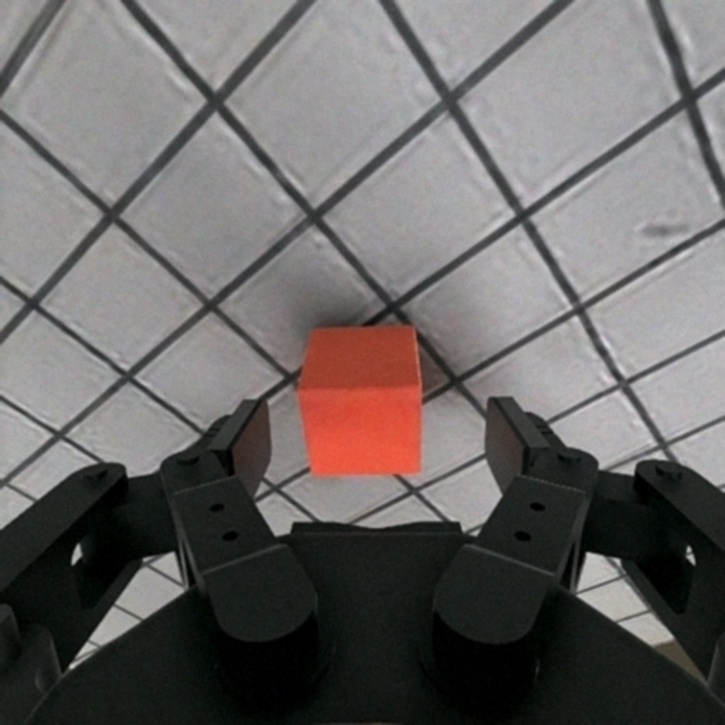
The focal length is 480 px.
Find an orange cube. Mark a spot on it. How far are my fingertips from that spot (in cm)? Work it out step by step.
Where the fingertips would meet: at (376, 425), depth ≈ 15.4 cm
Orange cube: at (353, 429), depth ≈ 14.1 cm
Ahead = object depth − fingertip depth = 14.1 − 15.4 = -1.3 cm
Right of the fingertips ≈ -0.7 cm
Down from the fingertips ≈ 0.0 cm
Total distance = √(ahead² + right² + down²) = √((-1.3)² + (-0.7)² + 0.0²) = 1.5 cm
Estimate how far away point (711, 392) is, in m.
0.17
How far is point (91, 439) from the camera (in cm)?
19.5
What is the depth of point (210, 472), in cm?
10.3
